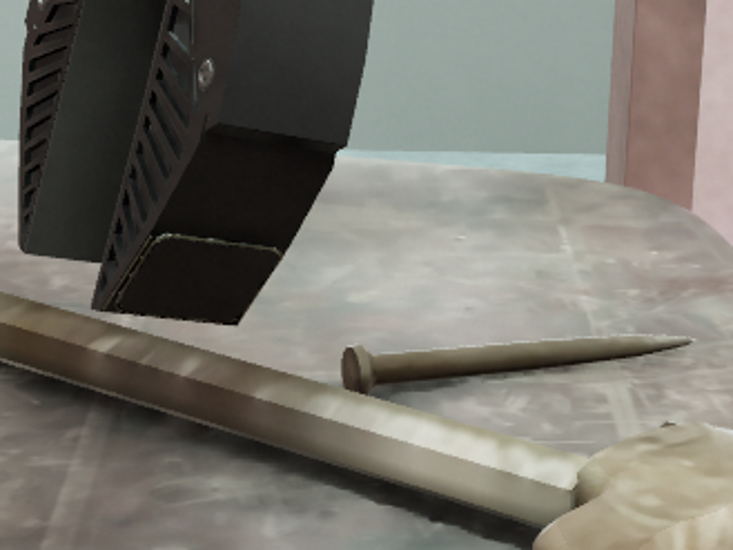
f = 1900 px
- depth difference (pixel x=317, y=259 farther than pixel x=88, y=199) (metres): 0.319
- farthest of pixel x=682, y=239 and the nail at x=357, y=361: pixel x=682, y=239
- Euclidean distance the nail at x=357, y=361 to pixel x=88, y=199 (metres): 0.199
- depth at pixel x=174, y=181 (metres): 0.318
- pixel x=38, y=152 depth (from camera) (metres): 0.374
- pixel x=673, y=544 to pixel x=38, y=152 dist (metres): 0.165
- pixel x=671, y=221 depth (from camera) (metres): 0.743
